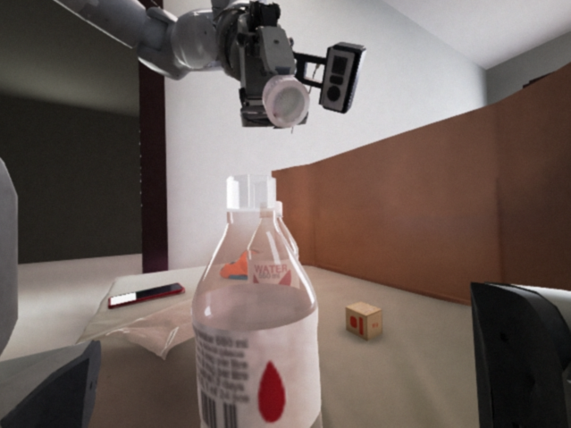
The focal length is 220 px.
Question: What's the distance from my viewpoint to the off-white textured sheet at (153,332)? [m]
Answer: 0.397

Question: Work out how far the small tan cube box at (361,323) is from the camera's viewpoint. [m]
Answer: 0.372

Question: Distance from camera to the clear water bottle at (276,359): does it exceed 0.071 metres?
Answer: yes

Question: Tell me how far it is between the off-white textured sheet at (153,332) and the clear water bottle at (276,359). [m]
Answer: 0.409

